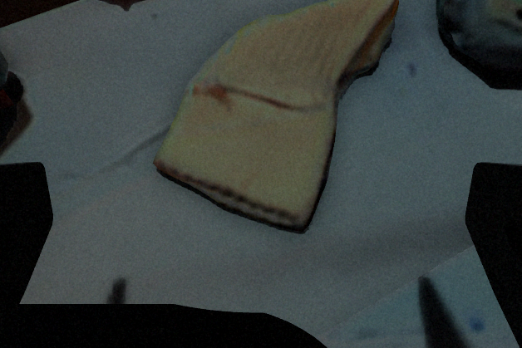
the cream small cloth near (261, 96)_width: 5 centimeters.
